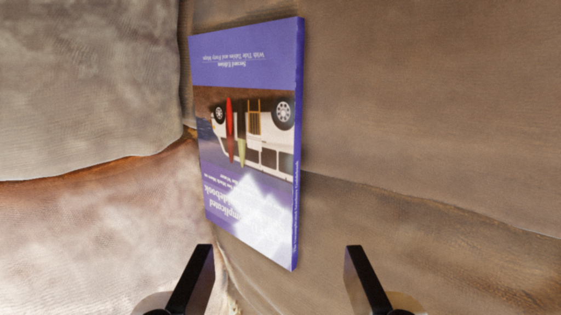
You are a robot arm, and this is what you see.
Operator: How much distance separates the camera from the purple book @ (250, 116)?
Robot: ~238 mm
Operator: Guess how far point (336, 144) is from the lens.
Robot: ~216 mm
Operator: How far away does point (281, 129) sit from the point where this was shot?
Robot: ~216 mm
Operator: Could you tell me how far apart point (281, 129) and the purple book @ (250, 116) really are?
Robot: ~40 mm
